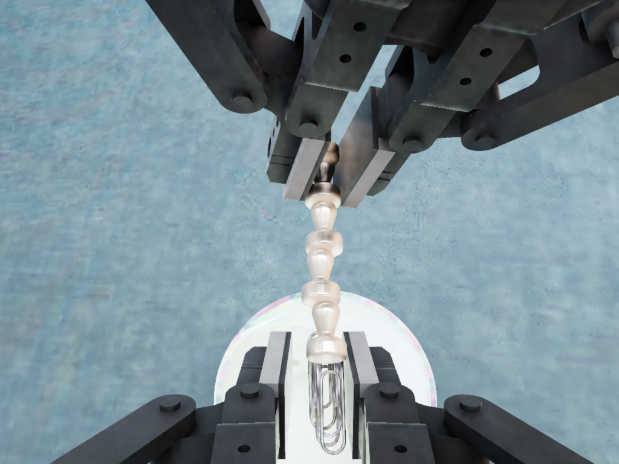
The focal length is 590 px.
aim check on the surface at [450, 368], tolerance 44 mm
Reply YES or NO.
NO.
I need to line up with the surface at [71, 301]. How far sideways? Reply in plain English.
From here, 130 mm to the left.
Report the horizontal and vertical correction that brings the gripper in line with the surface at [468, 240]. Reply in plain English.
Just 87 mm to the right and 2 mm up.
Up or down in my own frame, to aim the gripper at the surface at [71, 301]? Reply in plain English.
For pointing at the surface at [71, 301], the required vertical shift in the gripper frame is down.
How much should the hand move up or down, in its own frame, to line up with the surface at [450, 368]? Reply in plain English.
The TCP, moving up or down in gripper coordinates to center on the surface at [450, 368], needs to go 52 mm down.
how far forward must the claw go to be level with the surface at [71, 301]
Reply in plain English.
It's 129 mm.
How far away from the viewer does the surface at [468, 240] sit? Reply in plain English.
Looks like 328 mm.
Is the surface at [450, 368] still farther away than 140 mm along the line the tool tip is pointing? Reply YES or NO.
NO.
